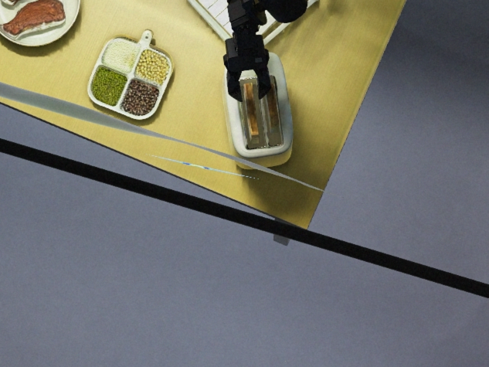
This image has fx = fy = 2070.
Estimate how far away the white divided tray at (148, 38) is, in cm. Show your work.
Real span ≈ 20.0 cm
Opposite edges: (115, 111), (150, 29)
Apparent span = √((150 − 115)² + (111 − 29)²) = 89 px
Depth = focal length × real span / apparent span = 2070 × 20.0 / 89 = 465.2 cm
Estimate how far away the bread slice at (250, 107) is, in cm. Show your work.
Real span ≈ 13.3 cm
Opposite edges: (247, 83), (255, 143)
Apparent span = √((255 − 247)² + (143 − 83)²) = 61 px
Depth = focal length × real span / apparent span = 2070 × 13.3 / 61 = 451.3 cm
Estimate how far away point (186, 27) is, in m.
4.646
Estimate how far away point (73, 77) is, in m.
4.634
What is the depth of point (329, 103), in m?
4.608
